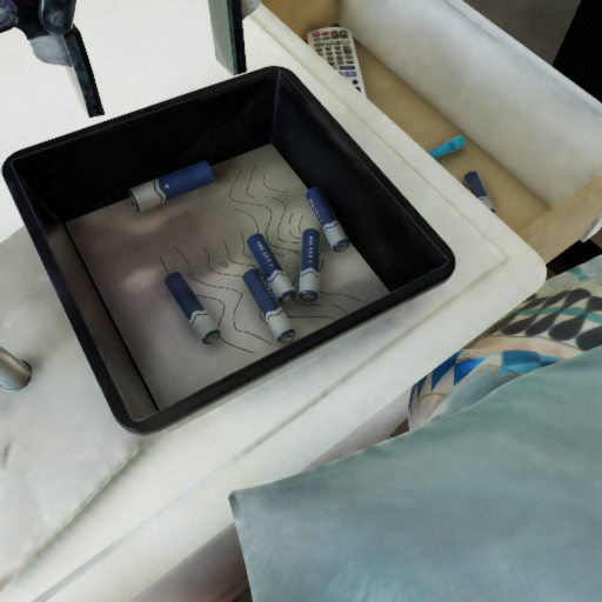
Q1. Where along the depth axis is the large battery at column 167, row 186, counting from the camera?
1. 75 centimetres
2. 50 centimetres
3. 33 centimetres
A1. 3.

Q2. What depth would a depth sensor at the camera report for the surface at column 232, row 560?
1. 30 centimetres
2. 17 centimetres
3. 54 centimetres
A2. 3.

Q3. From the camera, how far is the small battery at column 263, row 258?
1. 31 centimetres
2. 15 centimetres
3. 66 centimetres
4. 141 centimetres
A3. 1.

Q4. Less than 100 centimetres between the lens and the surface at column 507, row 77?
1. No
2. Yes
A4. 2.

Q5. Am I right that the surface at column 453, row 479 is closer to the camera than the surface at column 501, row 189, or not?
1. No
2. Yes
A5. 2.

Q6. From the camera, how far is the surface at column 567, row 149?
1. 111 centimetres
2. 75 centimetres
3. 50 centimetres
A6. 3.

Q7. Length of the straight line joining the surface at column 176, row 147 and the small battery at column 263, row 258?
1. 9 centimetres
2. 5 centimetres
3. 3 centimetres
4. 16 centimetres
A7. 1.

